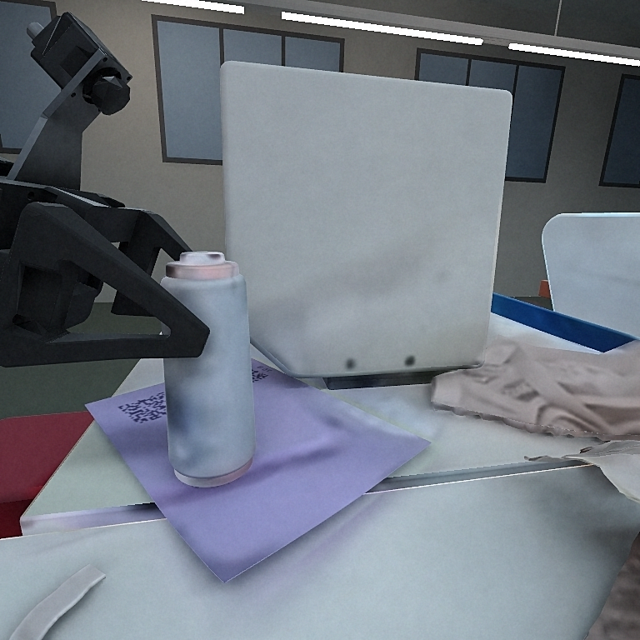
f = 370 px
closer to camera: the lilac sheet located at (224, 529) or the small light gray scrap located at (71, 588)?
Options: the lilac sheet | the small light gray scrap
the small light gray scrap
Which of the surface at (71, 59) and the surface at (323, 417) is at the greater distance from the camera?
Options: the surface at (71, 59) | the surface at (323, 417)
the surface at (323, 417)
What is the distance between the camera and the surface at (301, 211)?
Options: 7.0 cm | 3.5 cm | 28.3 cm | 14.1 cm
28.3 cm
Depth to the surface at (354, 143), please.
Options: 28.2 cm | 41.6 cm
28.2 cm
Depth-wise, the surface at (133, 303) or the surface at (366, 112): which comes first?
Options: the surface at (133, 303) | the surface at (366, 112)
the surface at (133, 303)
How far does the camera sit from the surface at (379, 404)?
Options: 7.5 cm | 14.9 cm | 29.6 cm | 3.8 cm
29.6 cm
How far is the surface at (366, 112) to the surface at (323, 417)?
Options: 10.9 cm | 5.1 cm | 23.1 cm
23.1 cm
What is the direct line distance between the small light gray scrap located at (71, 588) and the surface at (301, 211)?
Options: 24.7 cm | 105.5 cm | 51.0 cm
24.7 cm
